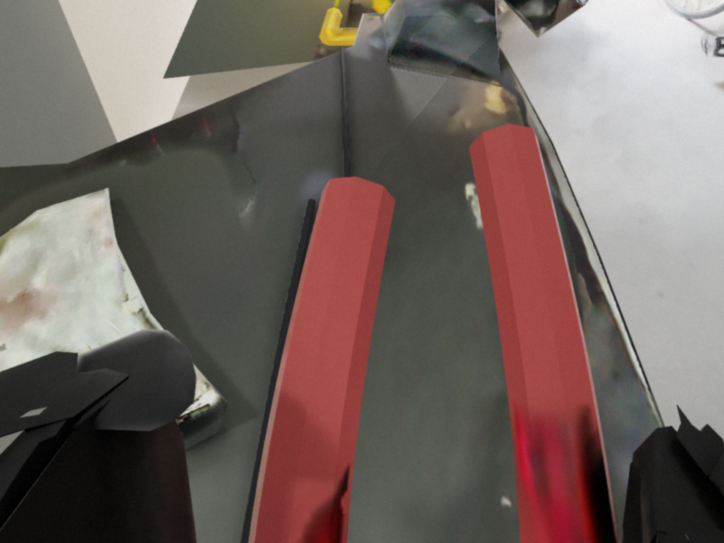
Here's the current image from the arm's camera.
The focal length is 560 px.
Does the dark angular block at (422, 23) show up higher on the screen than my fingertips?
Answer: Yes.
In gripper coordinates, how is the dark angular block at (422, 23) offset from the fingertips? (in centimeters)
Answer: 0.7 cm right; 6.7 cm up; 40.1 cm forward.
